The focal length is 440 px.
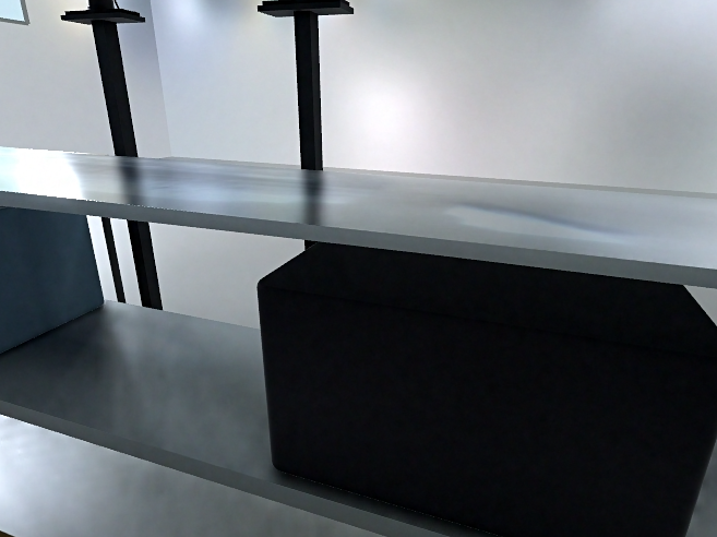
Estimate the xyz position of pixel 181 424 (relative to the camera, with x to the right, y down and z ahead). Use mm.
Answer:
(-297, 263, 786)

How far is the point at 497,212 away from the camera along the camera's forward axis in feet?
1.783

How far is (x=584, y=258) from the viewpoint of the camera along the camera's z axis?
0.386m

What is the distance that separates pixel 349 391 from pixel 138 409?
1.520 ft

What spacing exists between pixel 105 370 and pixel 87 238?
15.12 inches

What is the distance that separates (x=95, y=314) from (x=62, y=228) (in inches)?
9.12

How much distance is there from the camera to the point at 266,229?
1.658 ft

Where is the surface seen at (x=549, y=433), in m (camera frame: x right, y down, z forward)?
(0.219, 0.186, 0.489)

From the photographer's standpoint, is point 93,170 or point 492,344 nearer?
point 492,344

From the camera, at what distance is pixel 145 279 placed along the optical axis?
4.847 ft

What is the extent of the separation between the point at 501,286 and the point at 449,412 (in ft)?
0.563

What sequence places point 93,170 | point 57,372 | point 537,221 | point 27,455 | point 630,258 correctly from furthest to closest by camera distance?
point 27,455
point 57,372
point 93,170
point 537,221
point 630,258

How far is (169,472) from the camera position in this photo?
46.61 inches

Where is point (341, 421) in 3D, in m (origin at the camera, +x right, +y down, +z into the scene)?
(-0.019, 0.203, 0.598)

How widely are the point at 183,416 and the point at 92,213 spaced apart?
392mm

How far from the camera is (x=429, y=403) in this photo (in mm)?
535

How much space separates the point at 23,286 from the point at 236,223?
2.560 ft

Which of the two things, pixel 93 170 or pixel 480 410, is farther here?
pixel 93 170

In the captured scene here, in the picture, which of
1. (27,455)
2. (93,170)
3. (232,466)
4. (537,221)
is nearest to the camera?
(537,221)

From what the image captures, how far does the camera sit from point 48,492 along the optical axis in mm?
1141

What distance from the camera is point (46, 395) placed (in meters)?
0.869

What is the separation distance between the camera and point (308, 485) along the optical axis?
658 millimetres

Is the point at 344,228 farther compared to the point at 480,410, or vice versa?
the point at 480,410
